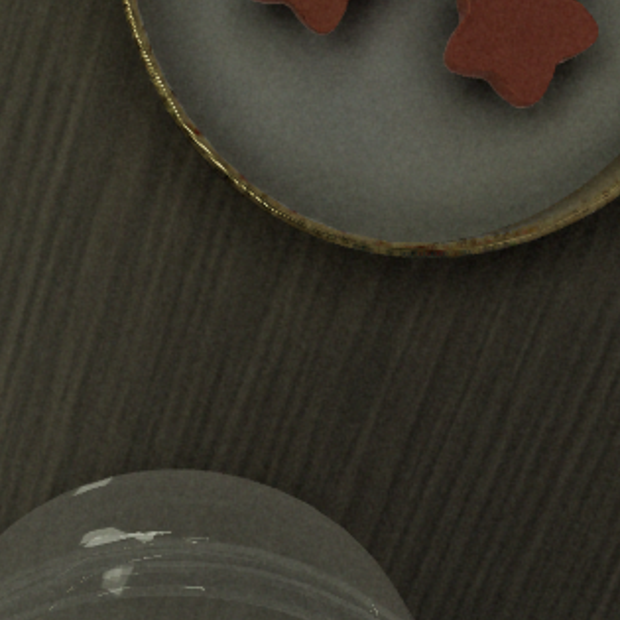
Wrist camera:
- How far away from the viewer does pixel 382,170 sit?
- 5.3 in.
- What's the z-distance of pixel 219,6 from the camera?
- 5.1 in.
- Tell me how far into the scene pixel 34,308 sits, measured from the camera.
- 5.2 in.
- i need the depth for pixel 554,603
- 5.8 in.
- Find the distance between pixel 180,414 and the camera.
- 5.4 in.
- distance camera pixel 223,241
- 5.3 in.
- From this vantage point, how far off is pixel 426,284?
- 5.5 in.
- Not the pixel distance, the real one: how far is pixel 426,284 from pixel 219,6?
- 2.0 in.
